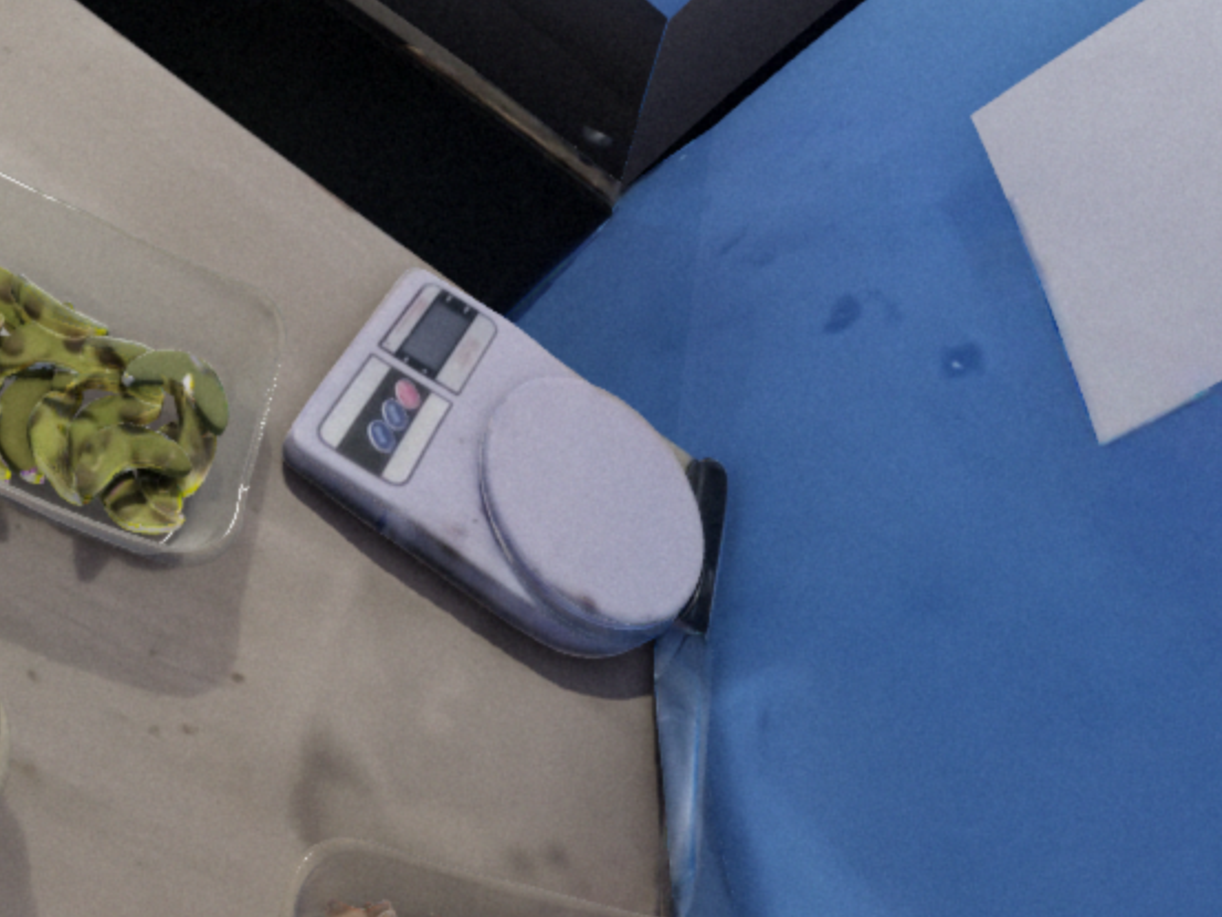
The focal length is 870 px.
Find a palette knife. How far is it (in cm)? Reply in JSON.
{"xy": [703, 907], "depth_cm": 36.6}
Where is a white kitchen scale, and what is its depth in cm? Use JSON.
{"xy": [485, 500], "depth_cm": 40.4}
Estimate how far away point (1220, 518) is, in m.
0.30
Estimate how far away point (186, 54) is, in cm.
85.3
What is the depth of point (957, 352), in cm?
47.2
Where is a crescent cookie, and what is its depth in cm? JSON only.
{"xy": [169, 361], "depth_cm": 30.6}
